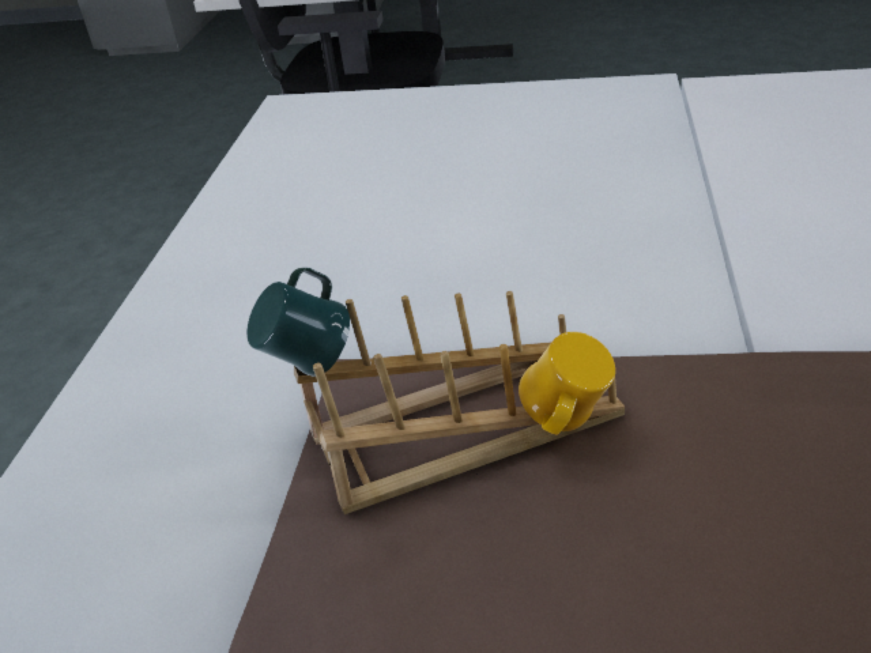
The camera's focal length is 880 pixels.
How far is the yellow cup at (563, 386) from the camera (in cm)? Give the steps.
Real size ≈ 9.7 cm
Endpoints: (534, 420), (602, 344)
Size in pixels = √((602 − 534)² + (420 − 344)²) = 102 px
Distance from the camera = focal length × real size ÷ size in pixels = 880 × 9.7 ÷ 102 = 83.7 cm
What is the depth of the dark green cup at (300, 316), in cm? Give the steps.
Real size ≈ 9.4 cm
Endpoints: (258, 296), (346, 339)
Size in pixels = √((346 − 258)² + (339 − 296)²) = 98 px
Distance from the camera = focal length × real size ÷ size in pixels = 880 × 9.4 ÷ 98 = 84.4 cm
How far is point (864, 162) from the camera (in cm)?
124.2
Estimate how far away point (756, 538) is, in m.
0.753
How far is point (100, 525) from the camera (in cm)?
84.6
